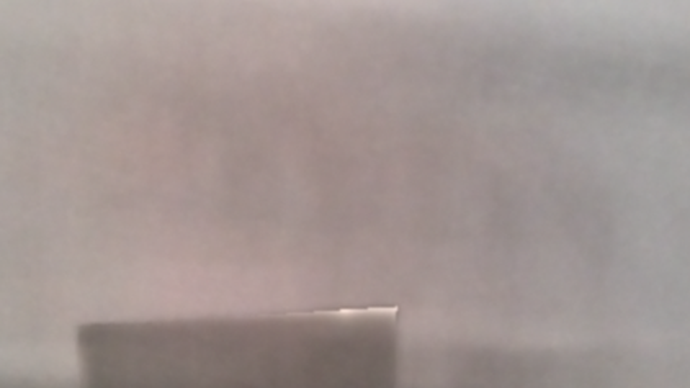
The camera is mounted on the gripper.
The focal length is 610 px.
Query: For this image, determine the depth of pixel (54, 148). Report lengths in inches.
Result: That's 3.9 in.
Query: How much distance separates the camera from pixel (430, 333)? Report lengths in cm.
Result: Close to 12.2 cm.
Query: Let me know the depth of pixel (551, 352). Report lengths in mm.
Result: That's 128 mm.
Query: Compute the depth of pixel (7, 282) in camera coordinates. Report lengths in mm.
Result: Roughly 104 mm from the viewpoint.
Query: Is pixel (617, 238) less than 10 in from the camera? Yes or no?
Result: yes
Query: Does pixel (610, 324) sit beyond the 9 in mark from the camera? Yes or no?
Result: no
